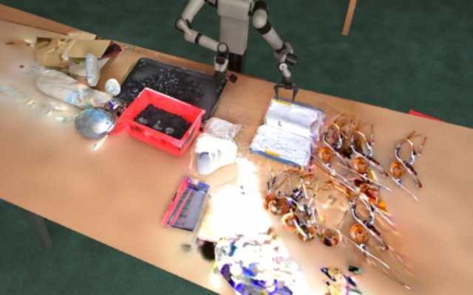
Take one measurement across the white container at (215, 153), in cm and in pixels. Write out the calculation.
Real span: about 23.1 cm
Edge pixels: (194, 153), (236, 153)
Span in the image = 236 - 194 = 42 px
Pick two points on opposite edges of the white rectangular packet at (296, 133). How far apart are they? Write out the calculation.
Real span: about 32.0 cm
Edge pixels: (263, 123), (315, 140)
Span in the image = sqrt((315 - 263)^2 + (140 - 123)^2) = 55 px
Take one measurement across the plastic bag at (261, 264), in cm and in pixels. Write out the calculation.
Real span: about 34.2 cm
Edge pixels: (216, 264), (289, 264)
Span in the image = 289 - 216 = 73 px
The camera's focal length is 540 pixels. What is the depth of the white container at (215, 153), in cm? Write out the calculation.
Depth = focal length * real span / span in the image = 540 * 23.1 / 42 = 297.0 cm
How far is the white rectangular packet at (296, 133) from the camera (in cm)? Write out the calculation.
Depth = focal length * real span / span in the image = 540 * 32.0 / 55 = 314.2 cm
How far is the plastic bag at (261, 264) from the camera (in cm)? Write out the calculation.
Depth = focal length * real span / span in the image = 540 * 34.2 / 73 = 253.0 cm
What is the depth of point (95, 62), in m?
3.226
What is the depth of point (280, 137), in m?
3.072
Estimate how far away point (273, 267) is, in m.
2.493
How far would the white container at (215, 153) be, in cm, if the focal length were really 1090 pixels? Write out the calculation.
Depth = focal length * real span / span in the image = 1090 * 23.1 / 42 = 599.5 cm
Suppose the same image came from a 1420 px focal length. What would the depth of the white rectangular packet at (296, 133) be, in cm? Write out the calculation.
Depth = focal length * real span / span in the image = 1420 * 32.0 / 55 = 826.2 cm
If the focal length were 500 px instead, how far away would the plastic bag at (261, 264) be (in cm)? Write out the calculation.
Depth = focal length * real span / span in the image = 500 * 34.2 / 73 = 234.2 cm
